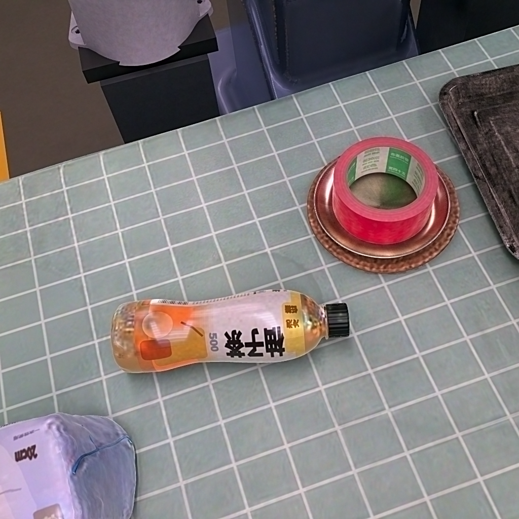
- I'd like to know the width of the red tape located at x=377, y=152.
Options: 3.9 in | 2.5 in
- 3.9 in
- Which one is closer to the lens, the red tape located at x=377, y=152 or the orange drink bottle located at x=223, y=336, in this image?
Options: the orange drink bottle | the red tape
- the orange drink bottle
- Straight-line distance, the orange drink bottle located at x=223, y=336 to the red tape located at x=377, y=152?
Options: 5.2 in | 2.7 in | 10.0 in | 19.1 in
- 10.0 in
